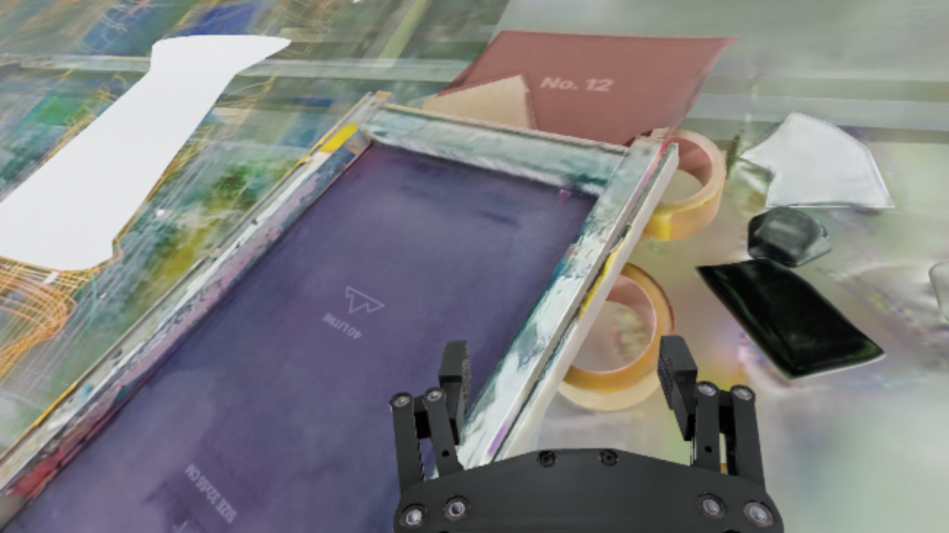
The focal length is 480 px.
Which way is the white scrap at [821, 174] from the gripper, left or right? Right
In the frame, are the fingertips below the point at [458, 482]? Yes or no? No
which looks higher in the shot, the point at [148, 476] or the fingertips The fingertips
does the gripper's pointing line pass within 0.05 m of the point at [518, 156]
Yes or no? Yes
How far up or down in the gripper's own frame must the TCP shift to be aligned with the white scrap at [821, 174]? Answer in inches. Down: 1.2 in
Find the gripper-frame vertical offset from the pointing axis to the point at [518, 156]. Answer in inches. Down: 0.8 in
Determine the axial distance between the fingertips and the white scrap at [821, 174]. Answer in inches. 11.6 in
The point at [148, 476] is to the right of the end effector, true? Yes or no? No
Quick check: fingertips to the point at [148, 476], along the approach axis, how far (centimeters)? 11.0 cm
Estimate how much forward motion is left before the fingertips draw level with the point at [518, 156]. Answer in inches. 11.9 in
